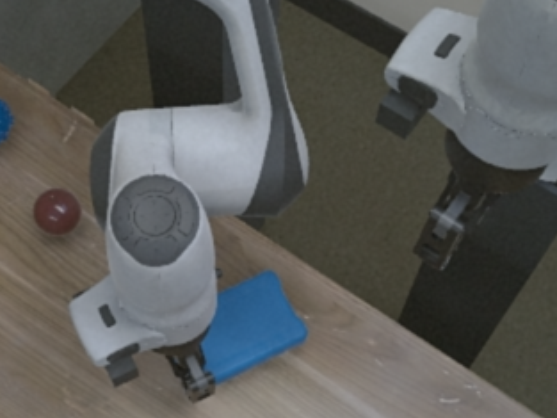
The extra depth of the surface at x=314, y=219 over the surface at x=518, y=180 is 56.7 inches.
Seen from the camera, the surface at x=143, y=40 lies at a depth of 93.0 inches.
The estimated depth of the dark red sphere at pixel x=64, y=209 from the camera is 44.7 inches.
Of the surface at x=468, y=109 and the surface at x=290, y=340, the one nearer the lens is the surface at x=468, y=109.
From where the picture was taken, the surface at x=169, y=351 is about 37.7 inches away.
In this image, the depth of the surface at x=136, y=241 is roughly 30.9 inches.
